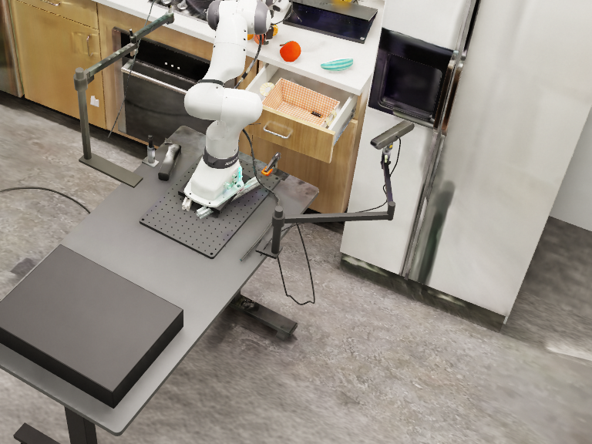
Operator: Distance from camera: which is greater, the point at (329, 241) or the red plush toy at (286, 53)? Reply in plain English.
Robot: Between the red plush toy at (286, 53) and the point at (329, 241), the one that lies farther from the camera is the point at (329, 241).
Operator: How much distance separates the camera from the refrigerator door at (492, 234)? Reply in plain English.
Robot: From where the picture was taken, the refrigerator door at (492, 234) is about 3.83 m away.
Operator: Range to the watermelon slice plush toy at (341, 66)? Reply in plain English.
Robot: Measured from the camera, the watermelon slice plush toy at (341, 66) is 3.88 m away.
